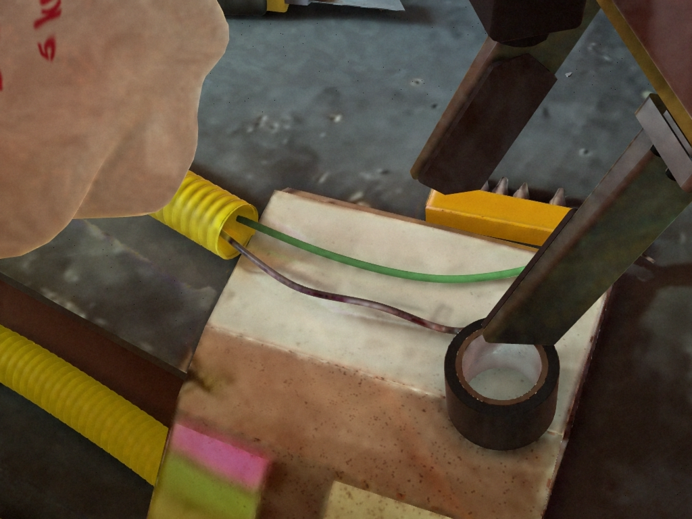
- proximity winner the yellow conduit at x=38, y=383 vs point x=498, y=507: point x=498, y=507
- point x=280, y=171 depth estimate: 521 mm
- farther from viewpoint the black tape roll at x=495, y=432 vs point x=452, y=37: point x=452, y=37
